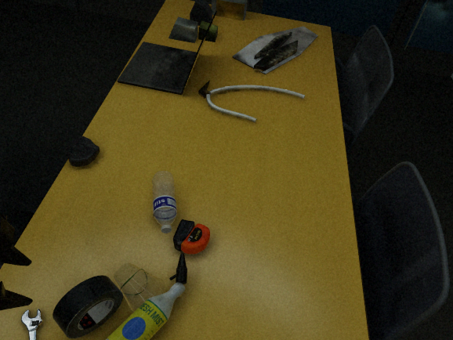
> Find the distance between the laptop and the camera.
1.405 meters
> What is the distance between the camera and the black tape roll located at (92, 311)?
0.770 meters
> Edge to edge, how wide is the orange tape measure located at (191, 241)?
0.087 meters
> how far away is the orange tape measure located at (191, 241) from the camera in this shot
0.900 meters
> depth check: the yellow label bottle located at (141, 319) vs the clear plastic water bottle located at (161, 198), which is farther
the clear plastic water bottle
